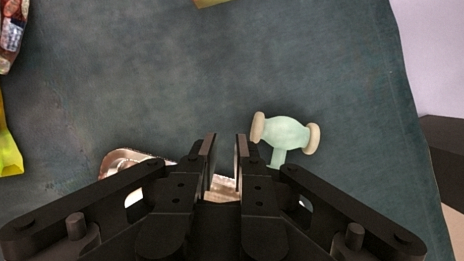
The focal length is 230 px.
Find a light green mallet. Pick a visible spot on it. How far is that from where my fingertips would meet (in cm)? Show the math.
Where the fingertips would meet: at (225, 151), depth ≈ 15.4 cm
Light green mallet: at (288, 137), depth ≈ 23.2 cm
Ahead = object depth - fingertip depth = 23.2 - 15.4 = 7.8 cm
Right of the fingertips ≈ 6.1 cm
Down from the fingertips ≈ -0.2 cm
Total distance = √(ahead² + right² + down²) = √(7.8² + 6.1² + (-0.2)²) = 9.9 cm
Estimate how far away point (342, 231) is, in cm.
8.3
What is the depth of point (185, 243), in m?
0.061
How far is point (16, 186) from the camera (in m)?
0.284
